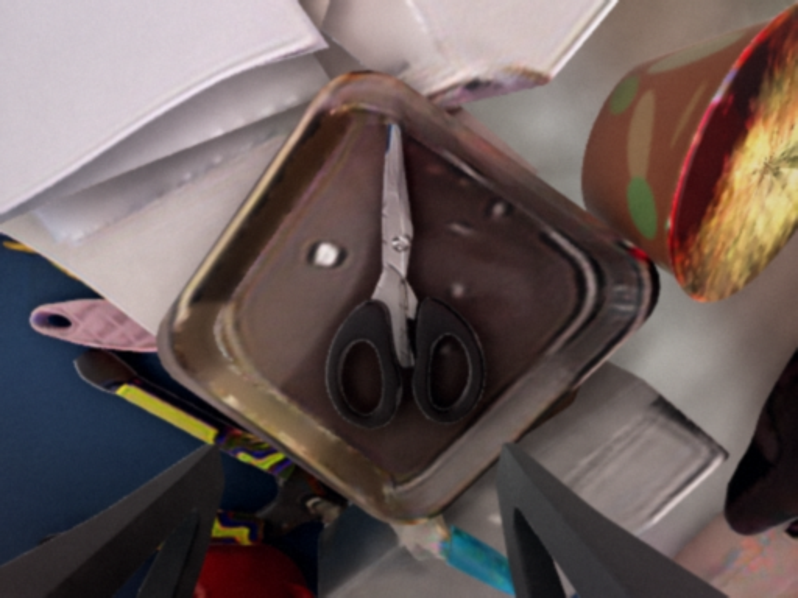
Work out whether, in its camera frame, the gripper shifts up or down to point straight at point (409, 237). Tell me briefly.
Camera frame says up.
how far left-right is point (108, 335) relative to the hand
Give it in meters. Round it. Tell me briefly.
Should be 0.13 meters left.
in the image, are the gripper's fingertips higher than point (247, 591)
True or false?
True.
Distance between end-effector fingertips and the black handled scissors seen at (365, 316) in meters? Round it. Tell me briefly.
About 0.07 meters.
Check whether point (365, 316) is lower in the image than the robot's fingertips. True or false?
False.
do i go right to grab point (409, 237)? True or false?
True.
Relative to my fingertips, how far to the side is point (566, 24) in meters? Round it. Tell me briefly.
It's 0.07 meters right.
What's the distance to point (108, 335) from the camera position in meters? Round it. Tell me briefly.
It's 0.22 meters away.
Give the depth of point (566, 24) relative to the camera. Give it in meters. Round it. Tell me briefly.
The depth is 0.16 meters.
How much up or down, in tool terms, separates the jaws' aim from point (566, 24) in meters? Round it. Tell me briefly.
0.11 meters up.
